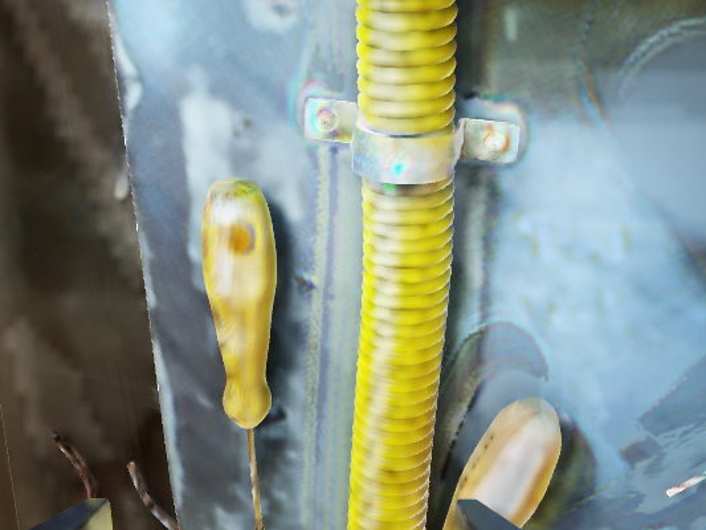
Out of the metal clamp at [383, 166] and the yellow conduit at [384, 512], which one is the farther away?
The yellow conduit.
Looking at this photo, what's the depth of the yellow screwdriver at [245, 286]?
Around 260mm.
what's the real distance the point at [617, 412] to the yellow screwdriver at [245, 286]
Around 118mm.
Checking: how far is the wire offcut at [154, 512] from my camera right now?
Around 445mm.
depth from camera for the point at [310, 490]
Around 315mm.
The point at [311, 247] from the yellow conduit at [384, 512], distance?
Around 84mm.
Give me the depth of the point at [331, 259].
Around 272mm.
